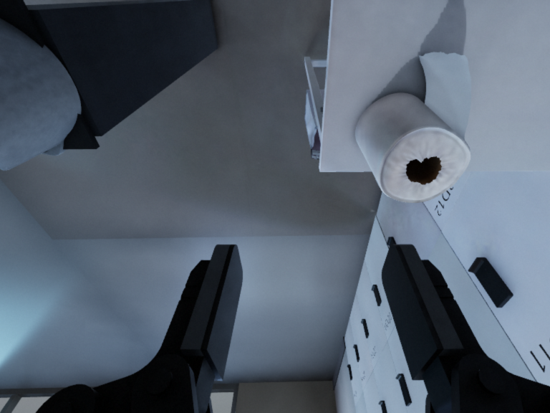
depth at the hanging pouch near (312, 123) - 543 millimetres.
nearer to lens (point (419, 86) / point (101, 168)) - Point (419, 86).
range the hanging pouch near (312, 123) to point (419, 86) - 254 millimetres.
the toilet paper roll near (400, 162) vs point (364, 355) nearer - The toilet paper roll near (400, 162).
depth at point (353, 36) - 284 millimetres.
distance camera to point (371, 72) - 305 millimetres.
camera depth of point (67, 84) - 331 millimetres.
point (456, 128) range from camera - 253 millimetres.
